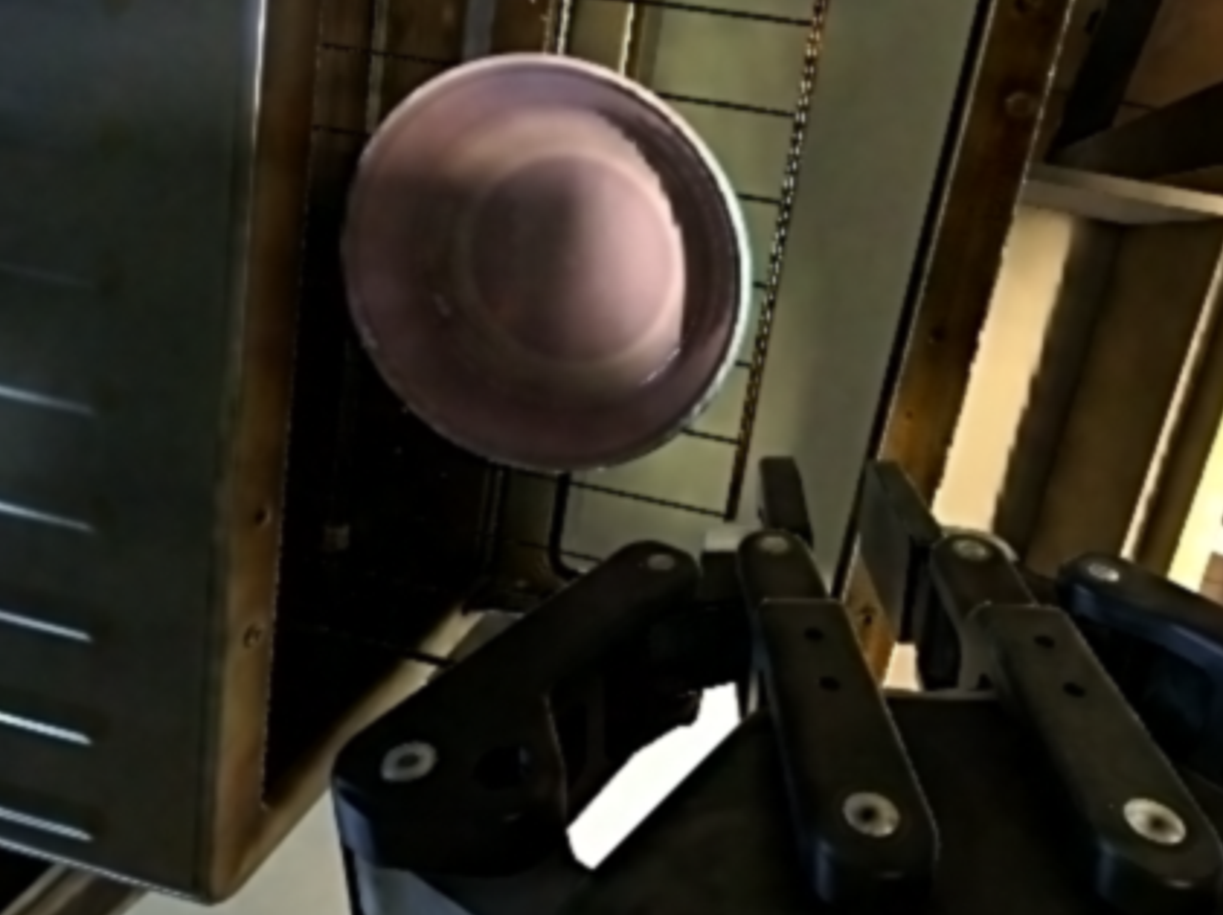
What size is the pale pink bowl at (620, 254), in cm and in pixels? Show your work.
Physical size ≈ 11.6 cm
Edge pixels: (393, 110), (696, 413)
Size in pixels = √((696 - 393)² + (413 - 110)²) = 429 px
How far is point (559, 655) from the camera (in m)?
0.10
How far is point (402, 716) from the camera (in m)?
0.09
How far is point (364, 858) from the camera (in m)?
0.08
